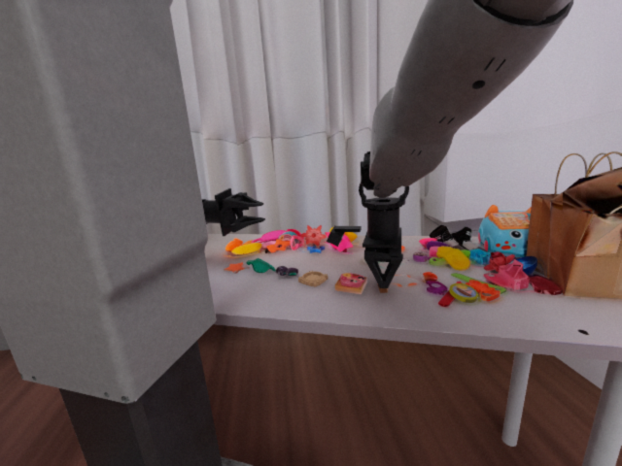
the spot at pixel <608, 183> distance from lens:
0.465 meters
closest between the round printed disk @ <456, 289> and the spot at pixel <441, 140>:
The spot at pixel <441, 140>
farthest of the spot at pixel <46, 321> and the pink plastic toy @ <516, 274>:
The pink plastic toy @ <516, 274>
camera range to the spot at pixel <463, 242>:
0.776 meters
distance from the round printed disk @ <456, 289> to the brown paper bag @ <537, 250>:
0.220 meters
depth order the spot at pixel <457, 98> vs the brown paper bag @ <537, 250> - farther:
The brown paper bag @ <537, 250>
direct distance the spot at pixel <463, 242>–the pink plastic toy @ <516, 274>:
0.205 meters
